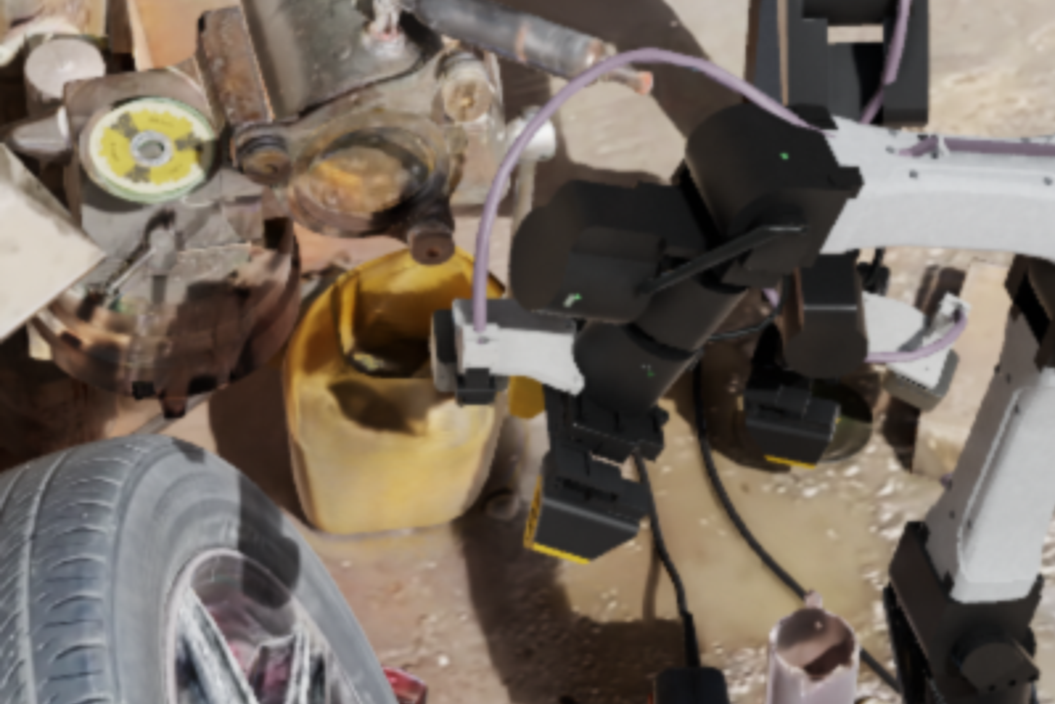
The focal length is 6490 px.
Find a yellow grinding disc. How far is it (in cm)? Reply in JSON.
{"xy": [194, 168], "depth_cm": 387.9}
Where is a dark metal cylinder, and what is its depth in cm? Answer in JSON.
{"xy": [352, 33], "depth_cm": 384.8}
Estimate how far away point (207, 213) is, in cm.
393.9
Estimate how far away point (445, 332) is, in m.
3.528
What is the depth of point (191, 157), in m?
3.885
